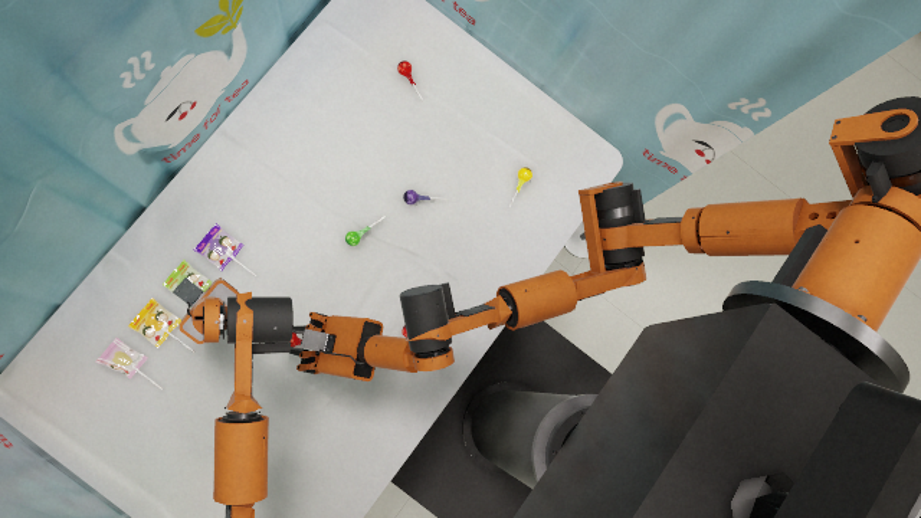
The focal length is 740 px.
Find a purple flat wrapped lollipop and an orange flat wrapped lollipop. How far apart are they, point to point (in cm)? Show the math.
Purple flat wrapped lollipop: pixel (210, 245), depth ≈ 121.7 cm
Orange flat wrapped lollipop: pixel (156, 323), depth ≈ 118.7 cm
Difference in the image plane ≈ 14.8 cm
Depth difference = 121.7 - 118.7 = 3.0 cm
Total distance = sqrt(difference in the image plane^2 + depth difference^2) = sqrt(14.8^2 + 3.0^2) = 15.1 cm
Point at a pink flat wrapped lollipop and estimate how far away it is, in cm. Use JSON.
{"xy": [125, 356], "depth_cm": 117.3}
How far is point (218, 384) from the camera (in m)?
1.192
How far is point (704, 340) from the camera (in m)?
0.654
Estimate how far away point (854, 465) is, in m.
0.404
